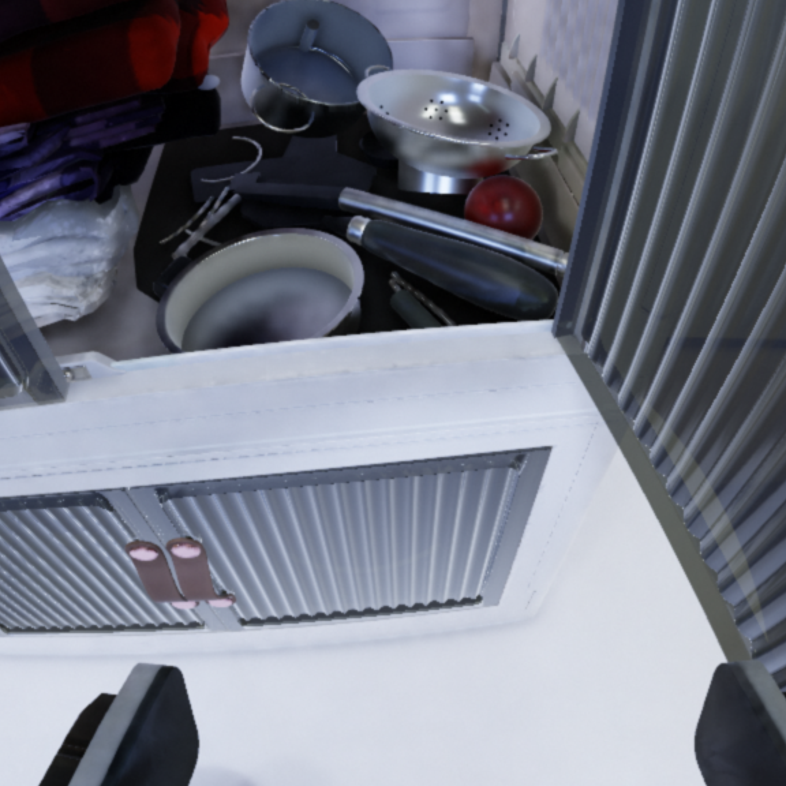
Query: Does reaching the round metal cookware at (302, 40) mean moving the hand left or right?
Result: That's left.
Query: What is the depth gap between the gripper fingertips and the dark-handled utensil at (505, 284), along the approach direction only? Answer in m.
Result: It's 0.187 m.
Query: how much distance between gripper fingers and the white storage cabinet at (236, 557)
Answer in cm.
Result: Distance is 27.1 cm.
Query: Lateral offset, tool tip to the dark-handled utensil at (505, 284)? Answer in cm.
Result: It comes to 3.5 cm to the right.
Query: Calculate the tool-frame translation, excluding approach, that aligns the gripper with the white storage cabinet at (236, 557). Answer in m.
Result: You'd move 0.104 m to the left and 0.111 m down.
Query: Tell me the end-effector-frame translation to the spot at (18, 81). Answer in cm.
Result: In the end effector's own frame, reaching the spot at (18, 81) takes a move of 16.0 cm to the left, 13.9 cm up and 14.3 cm forward.
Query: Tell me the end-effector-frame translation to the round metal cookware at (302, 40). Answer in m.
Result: The TCP reaches the round metal cookware at (302, 40) after a tool-frame translation of 0.072 m to the left, 0.187 m up and 0.319 m forward.
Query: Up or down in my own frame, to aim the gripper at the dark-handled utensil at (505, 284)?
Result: In gripper coordinates, pointing straight at the dark-handled utensil at (505, 284) requires the gripper to move up.
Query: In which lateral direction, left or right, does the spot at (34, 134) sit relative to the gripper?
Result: left
